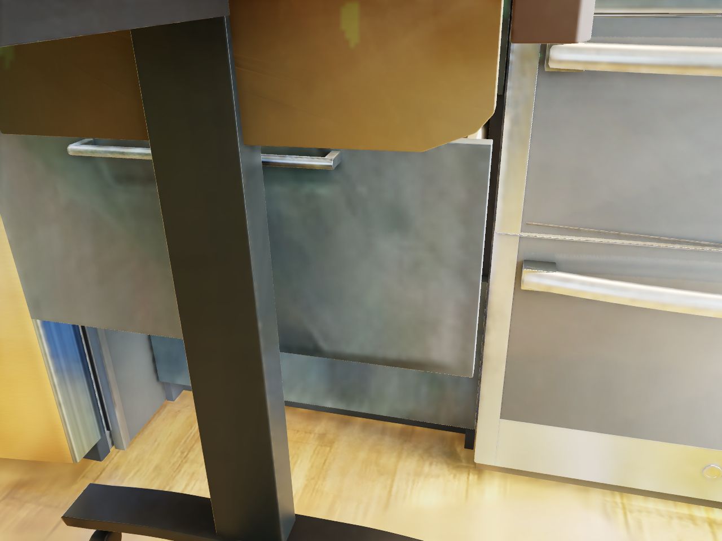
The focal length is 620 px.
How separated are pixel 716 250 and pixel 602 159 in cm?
20.7

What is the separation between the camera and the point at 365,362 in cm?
81.6

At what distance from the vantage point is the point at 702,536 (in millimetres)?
1021

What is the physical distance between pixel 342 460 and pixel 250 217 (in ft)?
2.270

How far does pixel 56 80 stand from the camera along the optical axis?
63.7 centimetres

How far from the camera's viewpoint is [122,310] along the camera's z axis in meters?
0.882

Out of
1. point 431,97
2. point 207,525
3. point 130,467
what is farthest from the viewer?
point 130,467

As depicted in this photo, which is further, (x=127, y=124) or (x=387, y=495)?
(x=387, y=495)

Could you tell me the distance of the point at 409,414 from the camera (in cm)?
118.5

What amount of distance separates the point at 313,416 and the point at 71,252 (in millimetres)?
636

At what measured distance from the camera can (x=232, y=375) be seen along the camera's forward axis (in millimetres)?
735

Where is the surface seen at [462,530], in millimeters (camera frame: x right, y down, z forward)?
(171, 439, 1039)

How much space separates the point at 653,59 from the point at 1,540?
3.988 feet

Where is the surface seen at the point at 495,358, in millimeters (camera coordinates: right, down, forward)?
(221, 144, 1014)

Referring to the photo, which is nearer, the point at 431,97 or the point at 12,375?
the point at 431,97

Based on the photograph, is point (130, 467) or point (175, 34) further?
point (130, 467)

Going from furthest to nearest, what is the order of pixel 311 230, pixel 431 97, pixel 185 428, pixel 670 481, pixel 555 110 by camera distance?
pixel 185 428 > pixel 670 481 > pixel 555 110 > pixel 311 230 > pixel 431 97

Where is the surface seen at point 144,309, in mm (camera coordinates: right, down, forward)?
(-306, 55, 870)

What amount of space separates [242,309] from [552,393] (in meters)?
0.579

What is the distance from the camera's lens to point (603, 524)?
3.431 feet

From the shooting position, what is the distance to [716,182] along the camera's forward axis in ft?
2.663

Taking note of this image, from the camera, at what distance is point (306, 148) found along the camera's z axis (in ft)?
2.309

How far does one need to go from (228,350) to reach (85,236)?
28.7 centimetres
